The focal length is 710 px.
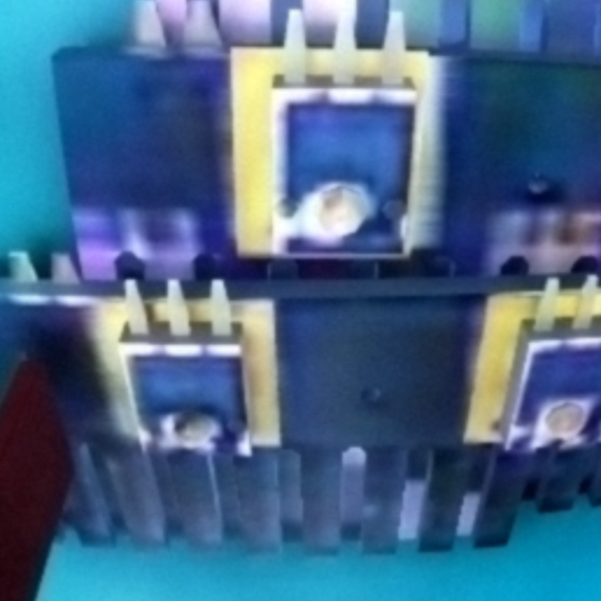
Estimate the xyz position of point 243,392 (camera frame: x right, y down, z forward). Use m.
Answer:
(-0.008, 0.012, 0.095)

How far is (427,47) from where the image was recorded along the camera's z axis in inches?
3.17

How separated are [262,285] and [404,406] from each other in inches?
1.12

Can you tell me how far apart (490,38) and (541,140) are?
0.01 m

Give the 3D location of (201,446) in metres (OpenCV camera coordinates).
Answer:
(-0.014, 0.021, 0.101)

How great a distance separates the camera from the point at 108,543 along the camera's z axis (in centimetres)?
12.8

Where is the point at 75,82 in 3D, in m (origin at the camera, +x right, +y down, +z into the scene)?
(-0.027, -0.025, 0.080)

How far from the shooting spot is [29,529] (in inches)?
3.20

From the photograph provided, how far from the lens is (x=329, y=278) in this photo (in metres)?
0.10

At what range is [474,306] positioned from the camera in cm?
9.3

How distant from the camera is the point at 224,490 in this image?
4.77 inches

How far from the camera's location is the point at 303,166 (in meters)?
0.08

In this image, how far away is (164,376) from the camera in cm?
9.3

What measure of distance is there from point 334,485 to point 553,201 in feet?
0.19

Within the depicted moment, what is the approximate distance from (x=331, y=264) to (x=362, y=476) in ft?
0.14

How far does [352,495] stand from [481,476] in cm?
2.2

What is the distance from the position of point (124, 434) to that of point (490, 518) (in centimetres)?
6.5

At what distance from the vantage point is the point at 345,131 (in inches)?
3.04
